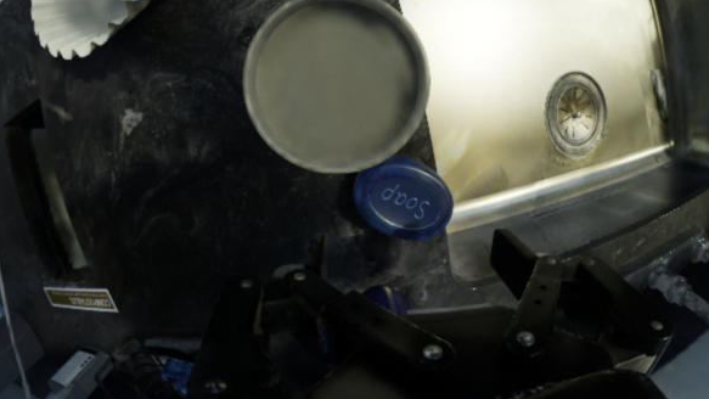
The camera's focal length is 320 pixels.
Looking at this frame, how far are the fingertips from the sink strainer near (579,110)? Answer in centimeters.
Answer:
39.2
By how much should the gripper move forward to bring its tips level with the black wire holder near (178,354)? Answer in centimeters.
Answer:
4.0
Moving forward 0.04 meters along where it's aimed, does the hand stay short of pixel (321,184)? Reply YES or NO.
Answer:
YES
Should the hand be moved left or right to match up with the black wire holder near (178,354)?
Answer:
left
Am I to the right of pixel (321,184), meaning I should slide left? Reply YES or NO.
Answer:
YES
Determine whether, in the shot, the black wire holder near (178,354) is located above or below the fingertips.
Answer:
below
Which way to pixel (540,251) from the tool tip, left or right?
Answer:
right
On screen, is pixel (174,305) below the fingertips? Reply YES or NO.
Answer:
YES
